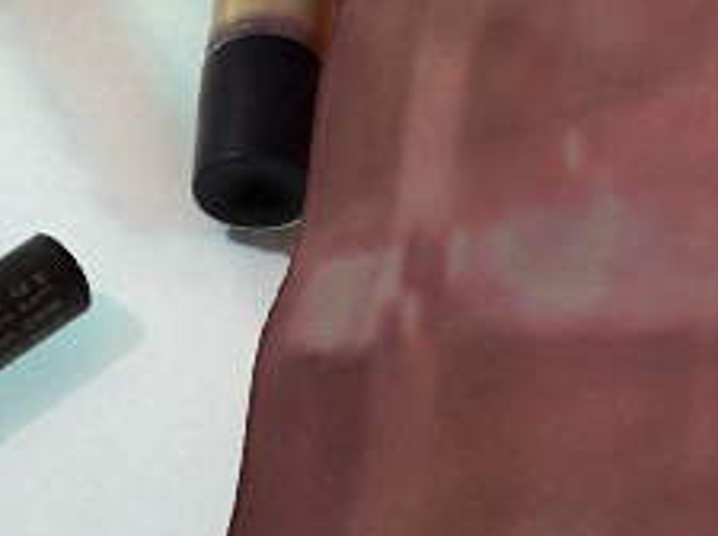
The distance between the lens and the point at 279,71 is 298 mm.
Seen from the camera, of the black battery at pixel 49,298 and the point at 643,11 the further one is the black battery at pixel 49,298.
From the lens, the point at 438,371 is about 159 mm away.
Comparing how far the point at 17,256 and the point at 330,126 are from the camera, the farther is the point at 17,256.
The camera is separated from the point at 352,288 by 168 mm.
